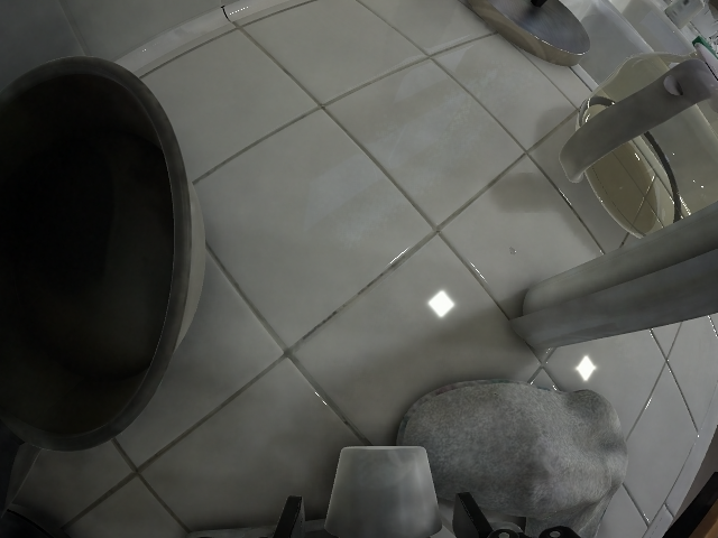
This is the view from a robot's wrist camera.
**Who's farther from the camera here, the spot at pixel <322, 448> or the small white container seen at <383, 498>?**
The spot at pixel <322, 448> is the more distant one.

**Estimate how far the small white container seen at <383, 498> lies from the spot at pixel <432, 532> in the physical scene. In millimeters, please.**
Roughly 29 mm.

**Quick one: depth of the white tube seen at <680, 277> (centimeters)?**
I'd say 9.4 cm.

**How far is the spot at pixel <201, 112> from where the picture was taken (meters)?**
The spot at pixel <201, 112> sits about 0.205 m away.

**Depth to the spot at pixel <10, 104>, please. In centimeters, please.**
Roughly 10.0 cm from the viewpoint.

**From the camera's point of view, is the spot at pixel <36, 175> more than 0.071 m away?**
yes

